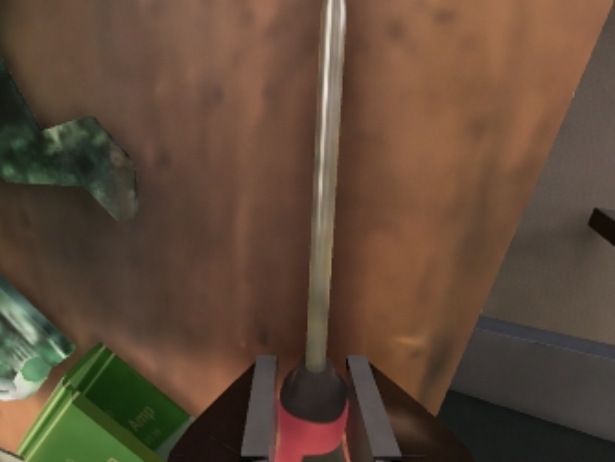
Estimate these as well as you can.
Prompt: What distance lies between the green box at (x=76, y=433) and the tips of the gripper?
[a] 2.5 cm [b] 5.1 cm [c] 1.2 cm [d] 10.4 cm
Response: [d]

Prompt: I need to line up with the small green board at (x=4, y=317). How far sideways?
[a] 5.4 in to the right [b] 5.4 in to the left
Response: [b]

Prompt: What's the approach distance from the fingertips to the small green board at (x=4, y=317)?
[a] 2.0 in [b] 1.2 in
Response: [a]

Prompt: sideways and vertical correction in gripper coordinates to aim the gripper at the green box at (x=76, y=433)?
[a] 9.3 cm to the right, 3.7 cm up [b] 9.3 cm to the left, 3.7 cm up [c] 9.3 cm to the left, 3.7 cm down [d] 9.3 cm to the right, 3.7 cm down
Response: [c]

